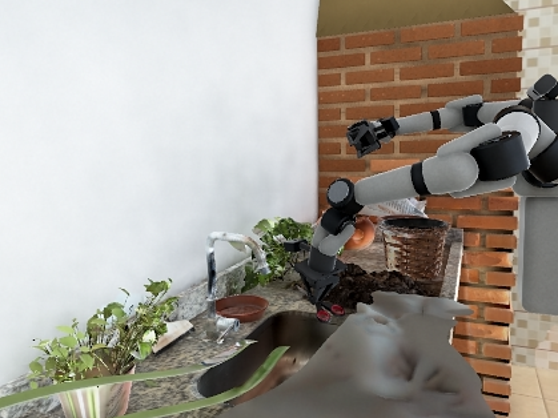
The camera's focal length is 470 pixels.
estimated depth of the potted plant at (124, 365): 0.72 m.
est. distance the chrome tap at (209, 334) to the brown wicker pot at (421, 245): 0.69 m.
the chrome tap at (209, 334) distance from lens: 1.02 m.
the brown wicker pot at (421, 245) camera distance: 1.39 m.
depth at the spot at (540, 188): 1.10 m.
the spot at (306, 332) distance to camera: 1.19 m.
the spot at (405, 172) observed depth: 0.87 m.
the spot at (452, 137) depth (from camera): 1.86 m.
